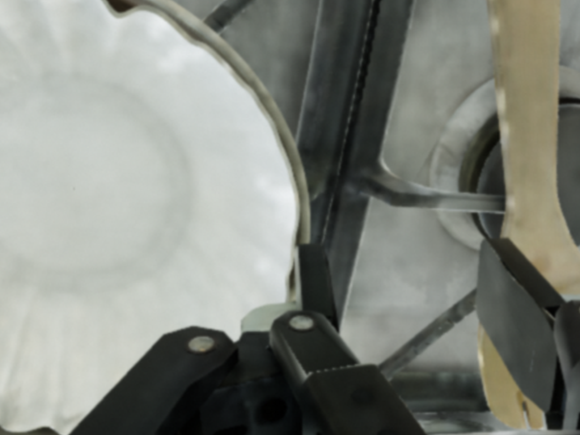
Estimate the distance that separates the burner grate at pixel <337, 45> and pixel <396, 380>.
7.3 inches
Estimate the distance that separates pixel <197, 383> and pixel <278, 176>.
4.1 inches
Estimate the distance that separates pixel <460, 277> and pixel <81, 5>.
10.4 inches
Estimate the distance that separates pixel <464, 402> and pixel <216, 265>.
7.6 inches
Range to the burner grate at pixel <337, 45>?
10.6 inches
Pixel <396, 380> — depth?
14.3 inches
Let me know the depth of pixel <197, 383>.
4.3 inches
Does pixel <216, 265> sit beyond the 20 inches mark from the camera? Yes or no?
no
